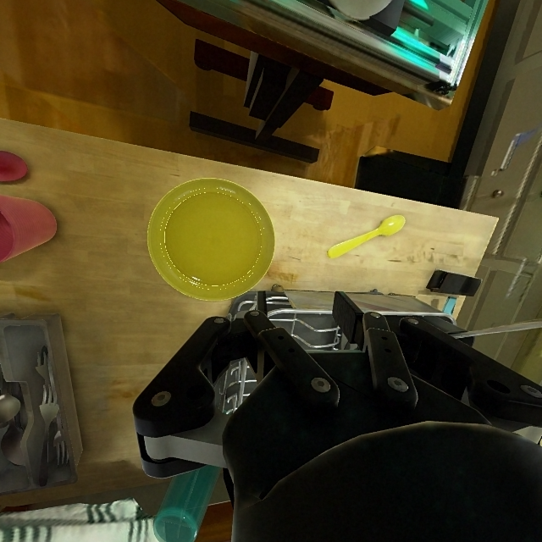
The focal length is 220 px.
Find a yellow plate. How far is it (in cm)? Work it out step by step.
Pixel: (214, 229)
Opposite edges: (147, 239), (275, 239)
Size in the image = 275 - 147 = 128 px
Actual size ~ 18.7 cm
Depth = focal length * actual size / size in the image = 220 * 18.7 / 128 = 32.1 cm
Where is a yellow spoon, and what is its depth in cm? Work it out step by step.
Pixel: (390, 224)
Opposite edges: (328, 257), (404, 218)
Size in the image = sqrt((404 - 328)**2 + (257 - 218)**2) = 85 px
Actual size ~ 15.8 cm
Depth = focal length * actual size / size in the image = 220 * 15.8 / 85 = 40.9 cm
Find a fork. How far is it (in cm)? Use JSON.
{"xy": [48, 413], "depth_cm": 33.6}
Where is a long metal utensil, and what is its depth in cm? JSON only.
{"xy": [528, 325], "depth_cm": 25.0}
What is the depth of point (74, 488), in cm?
43.4
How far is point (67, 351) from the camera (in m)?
0.35
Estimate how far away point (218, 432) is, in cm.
6.7
